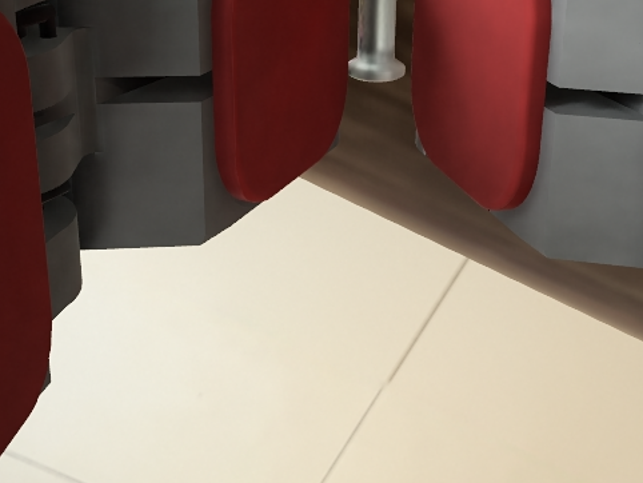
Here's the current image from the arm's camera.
what's the real distance the spot at pixel column 626, row 219 to the spot at pixel column 219, row 62 44 mm.
what's the real distance the spot at pixel column 78, row 186 to the spot at pixel column 34, row 198 31 mm.
what's the real distance the spot at pixel column 92, row 20 to the spot at pixel column 311, row 23 29 mm.
Tell me the distance from the viewpoint to the spot at pixel column 78, row 186. 109 mm.
what depth is the spot at pixel column 311, row 23 at 122 mm.
